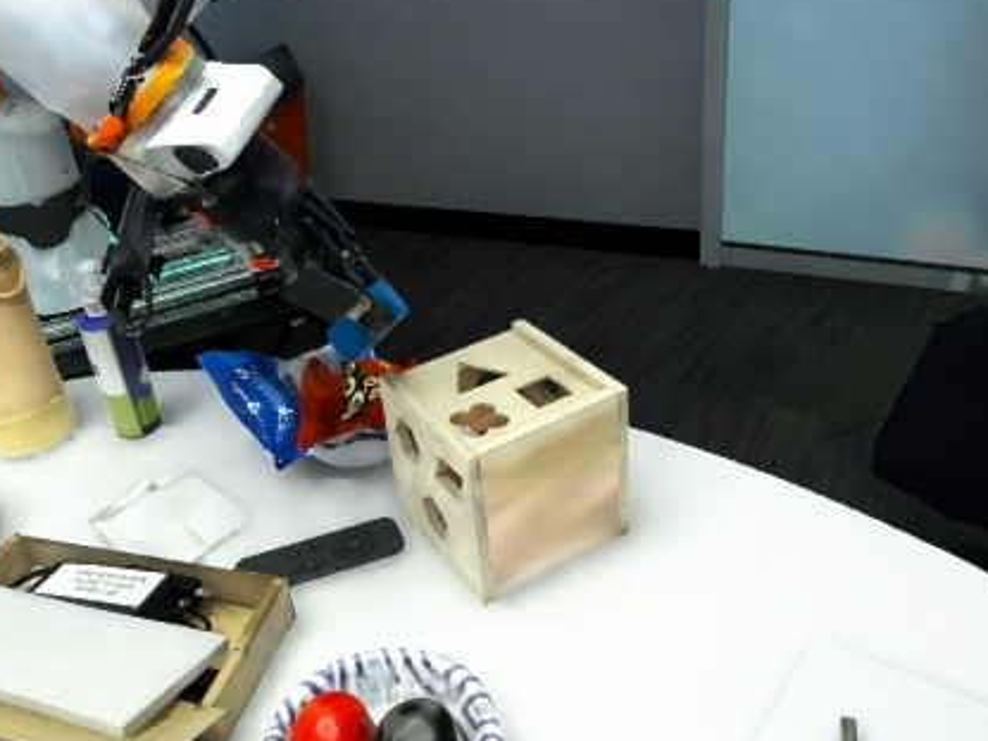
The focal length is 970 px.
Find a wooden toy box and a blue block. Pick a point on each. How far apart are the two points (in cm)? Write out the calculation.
Wooden toy box: at (548, 472), depth ~ 71.1 cm
Blue block: at (348, 332), depth ~ 71.7 cm
Offset in the image plane ~ 18.0 cm
Depth offset = 71.7 - 71.1 = 0.6 cm
Total distance = sqrt(offset in the image plane**2 + depth offset**2) = sqrt(18.0**2 + 0.6**2) = 18.0 cm
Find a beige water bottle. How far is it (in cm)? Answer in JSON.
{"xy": [3, 332], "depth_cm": 93.9}
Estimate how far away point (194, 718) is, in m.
0.610
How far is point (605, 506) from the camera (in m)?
0.757
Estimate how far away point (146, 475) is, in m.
0.947
